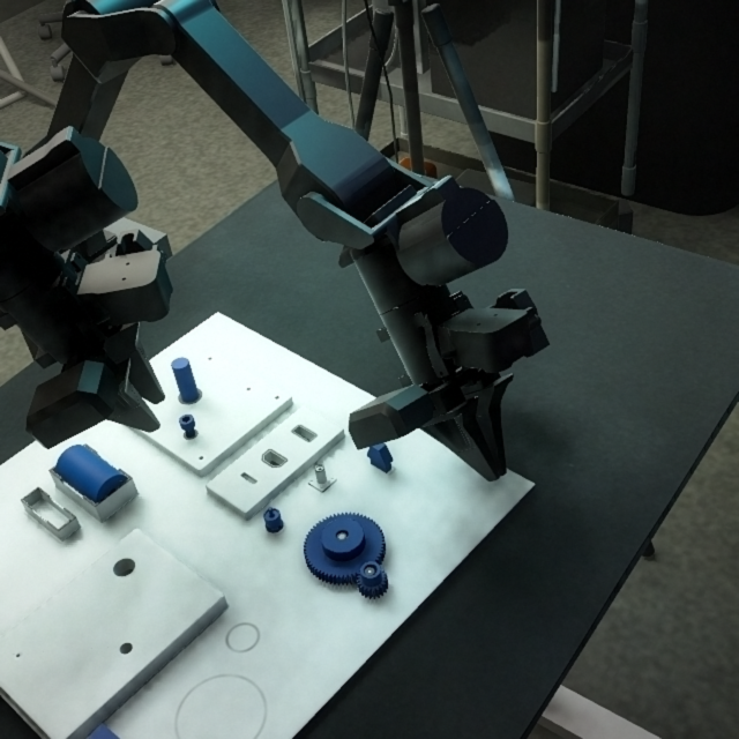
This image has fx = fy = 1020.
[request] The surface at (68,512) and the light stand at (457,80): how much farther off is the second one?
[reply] The gap is 54.9 centimetres.
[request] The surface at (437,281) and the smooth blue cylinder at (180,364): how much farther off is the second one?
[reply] The gap is 15.0 centimetres.
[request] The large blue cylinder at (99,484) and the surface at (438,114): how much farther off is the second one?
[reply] The gap is 126.2 centimetres.
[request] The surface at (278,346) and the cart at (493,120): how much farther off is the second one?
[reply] The gap is 103.1 centimetres.
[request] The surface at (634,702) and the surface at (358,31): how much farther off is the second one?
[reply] The gap is 80.1 centimetres.
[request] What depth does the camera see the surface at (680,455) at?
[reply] The camera is 82.4 centimetres from the surface at (680,455).
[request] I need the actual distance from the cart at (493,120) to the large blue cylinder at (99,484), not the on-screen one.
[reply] Best guess: 139.6 centimetres.
